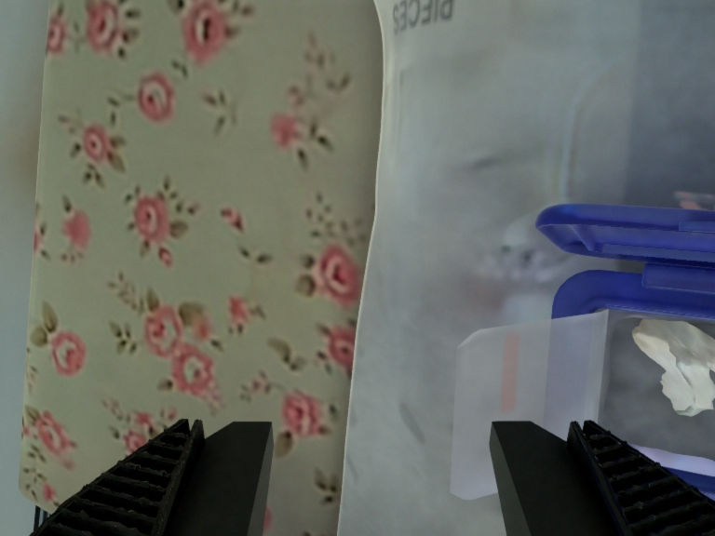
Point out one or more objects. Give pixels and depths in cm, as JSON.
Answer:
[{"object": "white wipe", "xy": [682, 368], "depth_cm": 16.7}]

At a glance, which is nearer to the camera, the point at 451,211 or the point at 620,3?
the point at 620,3

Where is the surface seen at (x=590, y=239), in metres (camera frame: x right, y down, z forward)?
(0.053, -0.006, 0.153)

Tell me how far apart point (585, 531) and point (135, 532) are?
79mm

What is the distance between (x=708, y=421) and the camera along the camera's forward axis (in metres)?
0.171

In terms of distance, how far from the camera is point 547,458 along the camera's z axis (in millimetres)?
140

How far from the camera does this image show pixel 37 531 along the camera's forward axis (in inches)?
4.56

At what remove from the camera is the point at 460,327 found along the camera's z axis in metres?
0.184

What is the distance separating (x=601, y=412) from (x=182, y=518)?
11.4 centimetres

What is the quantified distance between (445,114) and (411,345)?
0.223 ft

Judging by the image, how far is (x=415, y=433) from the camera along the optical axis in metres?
0.205

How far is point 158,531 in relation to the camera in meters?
0.115

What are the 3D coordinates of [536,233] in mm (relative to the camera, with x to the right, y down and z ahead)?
(45, -9, 168)

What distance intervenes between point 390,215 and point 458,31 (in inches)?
2.12

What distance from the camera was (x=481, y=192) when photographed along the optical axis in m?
0.166

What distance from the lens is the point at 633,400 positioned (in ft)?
0.584

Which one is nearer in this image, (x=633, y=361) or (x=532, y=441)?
(x=532, y=441)

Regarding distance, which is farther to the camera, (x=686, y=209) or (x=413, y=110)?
(x=413, y=110)
